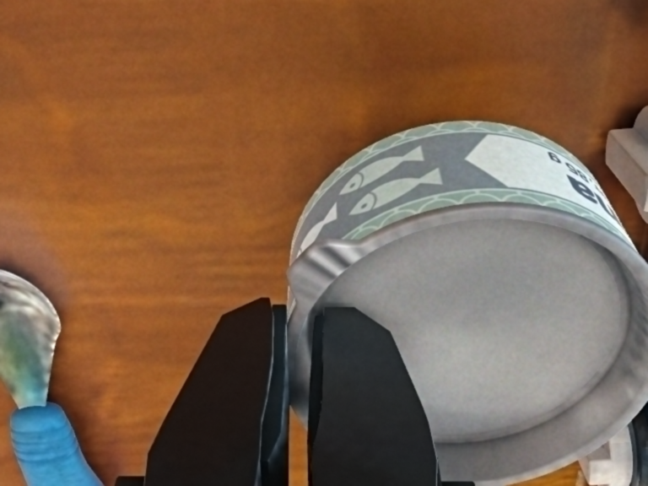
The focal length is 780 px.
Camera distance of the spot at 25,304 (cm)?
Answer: ~21.8 centimetres.
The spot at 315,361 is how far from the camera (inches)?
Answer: ~4.8 inches.
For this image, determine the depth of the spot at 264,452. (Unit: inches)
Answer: ~4.0 inches.
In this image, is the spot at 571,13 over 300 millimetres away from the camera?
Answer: No.
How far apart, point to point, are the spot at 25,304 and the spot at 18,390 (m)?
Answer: ~0.028 metres.
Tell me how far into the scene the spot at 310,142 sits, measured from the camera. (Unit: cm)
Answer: ~19.1 centimetres.
